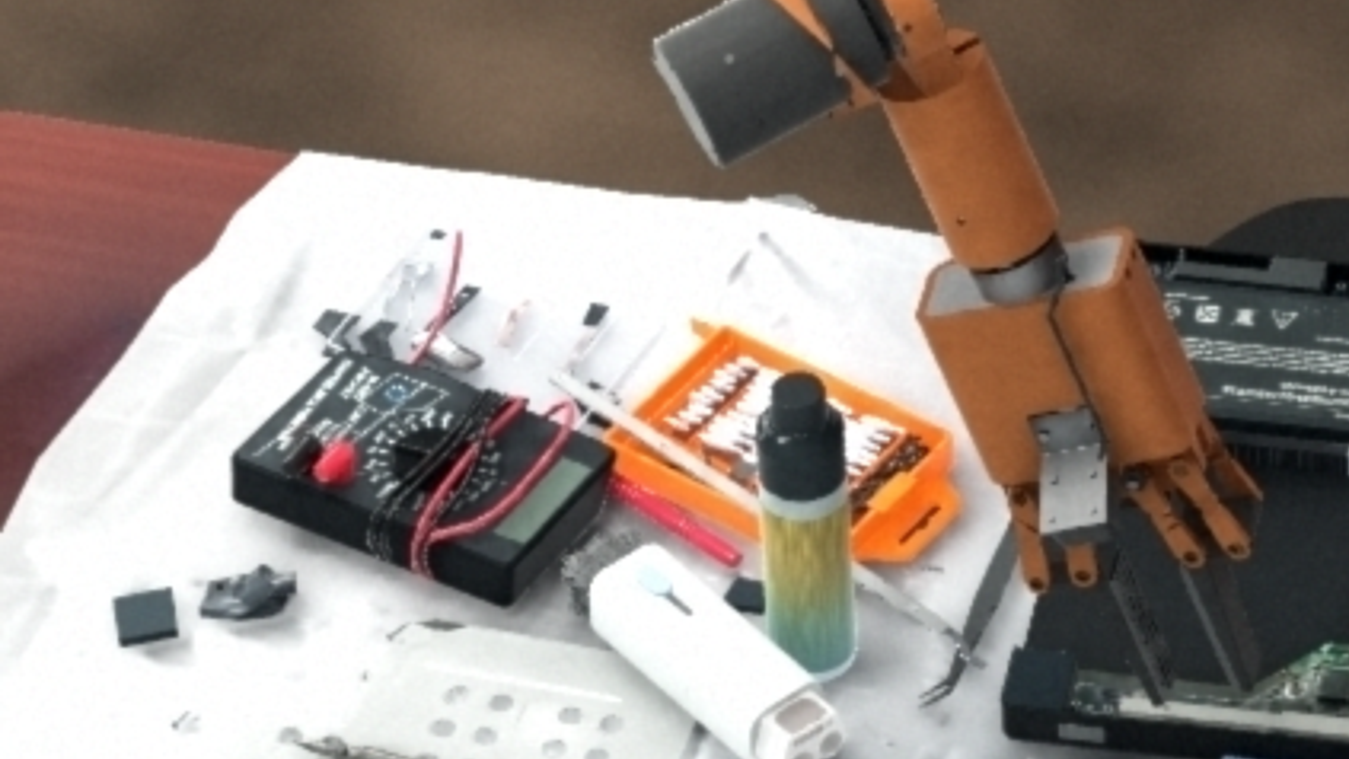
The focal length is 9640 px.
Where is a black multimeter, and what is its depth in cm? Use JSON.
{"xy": [495, 483], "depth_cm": 387.7}
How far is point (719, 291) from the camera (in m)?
3.997
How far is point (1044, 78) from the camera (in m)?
5.200
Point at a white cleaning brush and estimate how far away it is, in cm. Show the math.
Position in the image: (722, 696)
Edge pixels: (666, 694), (737, 612)
Size in pixels = √((737 - 666)² + (694 - 612)²) = 108 px
Physical size ≈ 4.3 cm
Depth = focal length · physical size / size in pixels = 9640 · 4.3 / 108 = 383.8 cm
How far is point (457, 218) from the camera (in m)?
4.032
